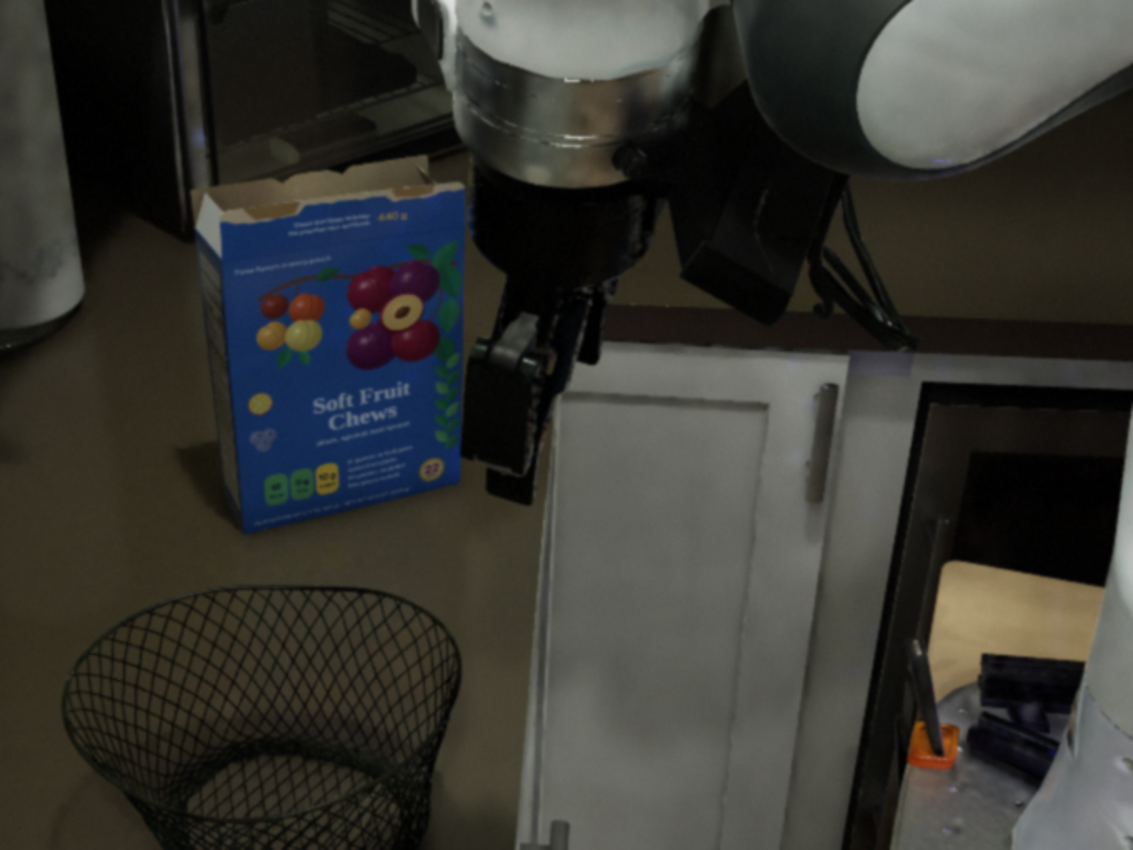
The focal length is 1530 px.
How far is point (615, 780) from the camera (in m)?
1.72
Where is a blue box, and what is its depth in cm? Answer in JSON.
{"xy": [292, 304], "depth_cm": 102.1}
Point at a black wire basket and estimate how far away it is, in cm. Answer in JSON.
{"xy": [135, 799], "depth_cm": 76.9}
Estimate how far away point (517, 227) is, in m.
0.58
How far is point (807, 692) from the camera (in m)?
1.67
